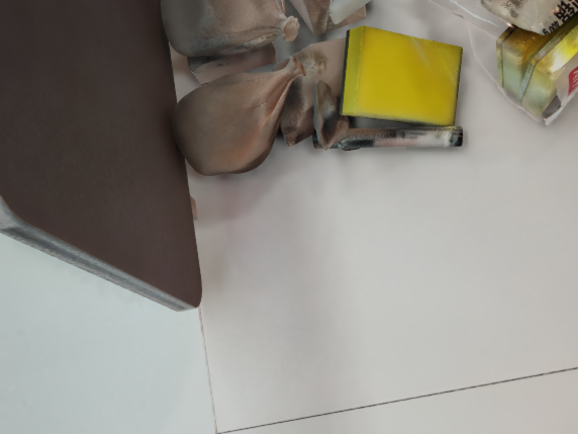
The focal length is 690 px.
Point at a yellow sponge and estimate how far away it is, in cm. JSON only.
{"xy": [389, 64], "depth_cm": 56.6}
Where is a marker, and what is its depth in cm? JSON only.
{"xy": [374, 138], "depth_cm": 60.8}
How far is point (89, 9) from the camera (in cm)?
44.8
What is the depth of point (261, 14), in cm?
55.2
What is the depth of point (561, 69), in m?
0.546
